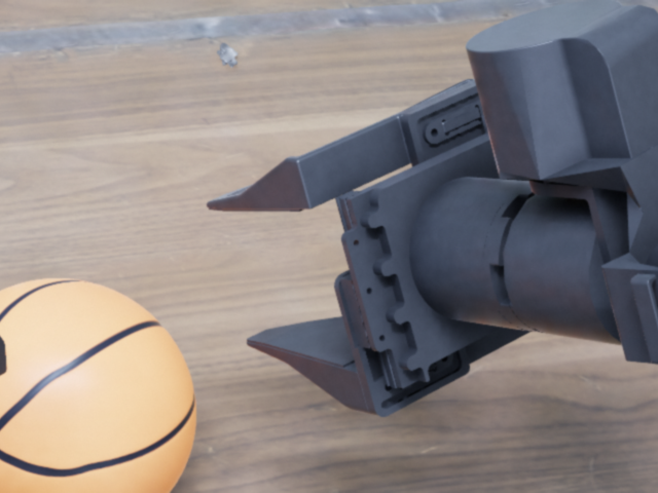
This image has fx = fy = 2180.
What's the distance from my viewpoint to pixel (221, 140)? Roughly is fine. Write numbers in words.
=> One hundred seventeen centimetres.
Is it more than 200 centimetres from the camera to pixel (51, 185)? True or false?
=> False.
Does pixel (150, 287) sit beyond the 44 centimetres mark from the camera? True or false?
=> True.
Please tell me the depth of pixel (97, 287) as seen from the camera. Roughly is fine. Write numbers in words.
=> Ninety-four centimetres.
